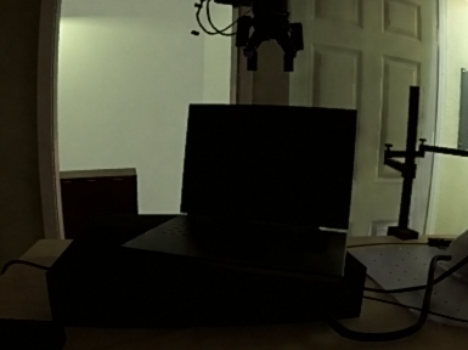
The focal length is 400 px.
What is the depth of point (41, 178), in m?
1.46
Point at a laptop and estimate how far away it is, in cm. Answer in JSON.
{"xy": [278, 148], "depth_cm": 74.5}
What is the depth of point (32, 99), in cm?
137.7
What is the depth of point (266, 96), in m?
1.66
